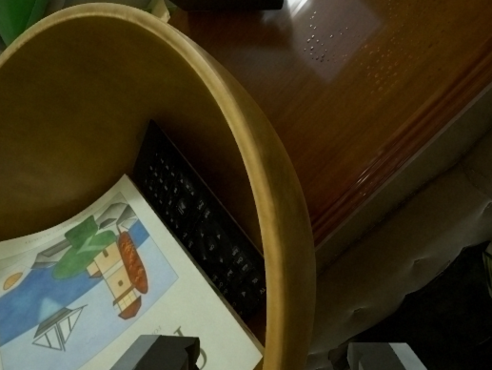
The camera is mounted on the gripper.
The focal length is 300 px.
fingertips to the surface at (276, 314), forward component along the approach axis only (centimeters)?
The forward offset of the surface at (276, 314) from the gripper's fingertips along the gripper's axis is 1.5 centimeters.
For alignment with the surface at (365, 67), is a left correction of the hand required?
No
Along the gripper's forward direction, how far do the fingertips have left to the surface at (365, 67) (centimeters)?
The remaining forward travel before the fingers are even with the surface at (365, 67) is 14.5 centimeters.
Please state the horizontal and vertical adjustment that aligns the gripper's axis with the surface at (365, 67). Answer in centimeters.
To line the gripper up with the surface at (365, 67) in its own frame, it should move 6.4 centimeters to the right and 12.7 centimeters up.
